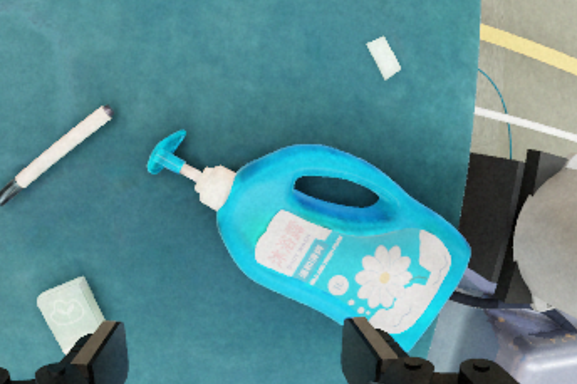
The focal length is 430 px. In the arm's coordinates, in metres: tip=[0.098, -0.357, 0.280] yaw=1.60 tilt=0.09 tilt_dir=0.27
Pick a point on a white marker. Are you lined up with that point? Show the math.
White marker: at (57, 150)
Spot straight below the gripper: (227, 218)
Offset right in the image ≈ -0.152 m
Offset up in the image ≈ 0.058 m
Image right, in the arm's axes = (cos(yaw), sin(yaw)) = (cos(1.60), sin(1.60)) = (-0.029, 1.000)
Image up, in the arm's axes = (-sin(yaw), cos(yaw)) = (-1.000, -0.029)
Move = offset right · image right + offset up · image up = -0.152 · (-0.029, 1.000) + 0.058 · (-1.000, -0.029) = (-0.054, -0.154) m
Target = tip + move = (0.098, -0.357) + (-0.054, -0.154) = (0.044, -0.511) m
Distance to move = √((-0.054)² + (-0.154)²) = 0.163 m
Lined up (within 0.02 m)? 0.163 ≥ 0.02, so no
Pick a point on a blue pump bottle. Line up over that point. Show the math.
Blue pump bottle: at (346, 260)
Spot straight below the gripper: (227, 218)
Offset right in the image ≈ 0.096 m
Offset up in the image ≈ -0.035 m
Image right, in the arm's axes = (cos(yaw), sin(yaw)) = (cos(1.60), sin(1.60)) = (-0.029, 1.000)
Image up, in the arm's axes = (-sin(yaw), cos(yaw)) = (-1.000, -0.029)
Move = offset right · image right + offset up · image up = 0.096 · (-0.029, 1.000) + (-0.035) · (-1.000, -0.029) = (0.032, 0.097) m
Target = tip + move = (0.098, -0.357) + (0.032, 0.097) = (0.130, -0.260) m
Distance to move = √(0.032² + 0.097²) = 0.102 m
Lined up before moving (within 0.02 m)? 0.102 ≥ 0.02, so no
